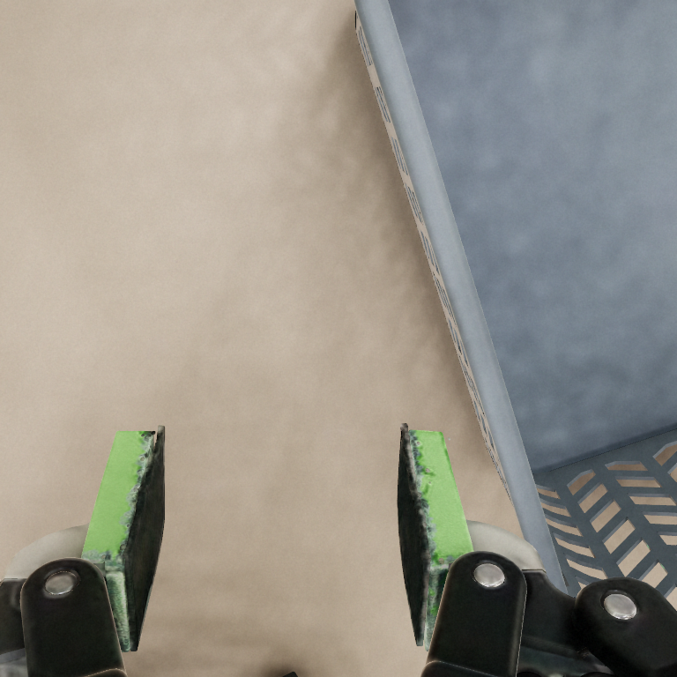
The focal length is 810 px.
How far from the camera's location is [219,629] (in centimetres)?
34.7

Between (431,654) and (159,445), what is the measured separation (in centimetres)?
6.9

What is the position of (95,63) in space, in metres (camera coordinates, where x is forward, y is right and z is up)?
(0.278, -0.083, 0.095)

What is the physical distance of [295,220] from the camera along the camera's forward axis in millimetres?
298

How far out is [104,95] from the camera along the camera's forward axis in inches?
11.09

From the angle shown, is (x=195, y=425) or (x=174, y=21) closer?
(x=174, y=21)

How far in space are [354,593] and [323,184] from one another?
0.568ft

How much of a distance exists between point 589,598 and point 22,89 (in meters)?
0.250

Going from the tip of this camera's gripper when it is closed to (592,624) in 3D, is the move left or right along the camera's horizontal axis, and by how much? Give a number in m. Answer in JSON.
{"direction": "right", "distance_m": 0.048}

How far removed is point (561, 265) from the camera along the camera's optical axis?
30.7 centimetres

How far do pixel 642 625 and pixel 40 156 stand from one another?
250 millimetres

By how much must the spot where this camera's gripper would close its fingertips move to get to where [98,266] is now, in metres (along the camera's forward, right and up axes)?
(0.130, -0.077, 0.053)

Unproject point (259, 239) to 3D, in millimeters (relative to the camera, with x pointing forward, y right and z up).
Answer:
(299, -29, 37)

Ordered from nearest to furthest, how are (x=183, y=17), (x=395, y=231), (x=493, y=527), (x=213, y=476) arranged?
(x=493, y=527), (x=183, y=17), (x=395, y=231), (x=213, y=476)

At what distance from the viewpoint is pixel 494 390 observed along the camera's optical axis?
0.595ft

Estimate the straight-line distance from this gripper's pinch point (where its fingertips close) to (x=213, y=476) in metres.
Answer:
0.165

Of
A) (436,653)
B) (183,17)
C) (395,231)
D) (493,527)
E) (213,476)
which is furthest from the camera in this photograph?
(213,476)

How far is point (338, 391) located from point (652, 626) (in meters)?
0.210

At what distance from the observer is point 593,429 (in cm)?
32.8

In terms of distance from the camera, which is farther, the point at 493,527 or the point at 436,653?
the point at 493,527

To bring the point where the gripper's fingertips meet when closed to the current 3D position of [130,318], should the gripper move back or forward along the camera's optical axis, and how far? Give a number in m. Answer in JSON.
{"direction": "forward", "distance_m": 0.137}

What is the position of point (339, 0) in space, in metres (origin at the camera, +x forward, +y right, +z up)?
(0.277, 0.000, 0.116)

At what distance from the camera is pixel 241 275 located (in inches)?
11.93

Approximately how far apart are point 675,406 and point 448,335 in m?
0.099

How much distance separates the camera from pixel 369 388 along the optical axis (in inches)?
12.57

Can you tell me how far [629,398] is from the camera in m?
0.325
